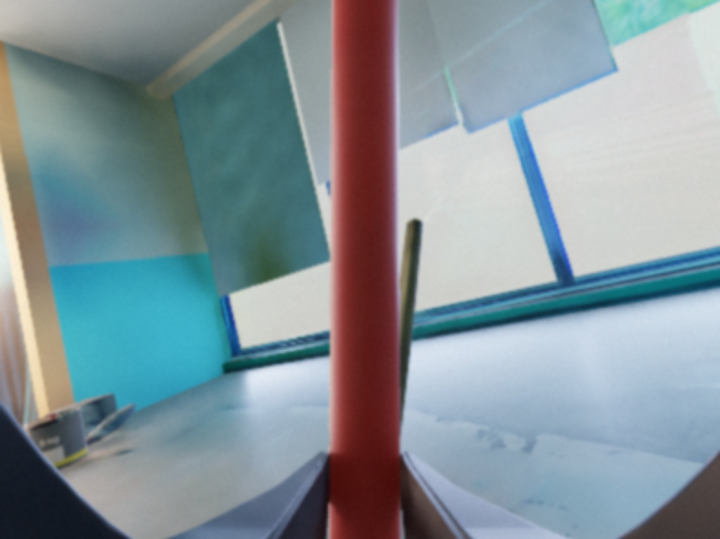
Q: I need the actual distance from the surface at <380, 122> to the surface at <343, 365>, not the on-screen one.
a: 3 inches b: 5 inches
A: a
Q: Tell me if the surface at <358, 155> is nearer to the camera than 2 inches.
a: No b: Yes
A: a
Q: what is distance of the surface at <339, 370> to the camera
a: 7 inches b: 3 inches c: 11 inches d: 4 inches
A: d
Q: Depth of the surface at <367, 370> from the viewer?
a: 4 inches b: 6 inches
A: a
Q: Compute the norm of the vector from the surface at <334, 272> to the surface at <367, 370>.
a: 2 inches b: 1 inch
A: b
Q: Tell me how far into the scene the surface at <380, 122> sits, measured from the camera.
a: 2 inches b: 4 inches c: 8 inches
A: b
Q: Is the gap between the camera and the surface at <343, 365> smaller than 2 inches?
a: Yes b: No
A: b
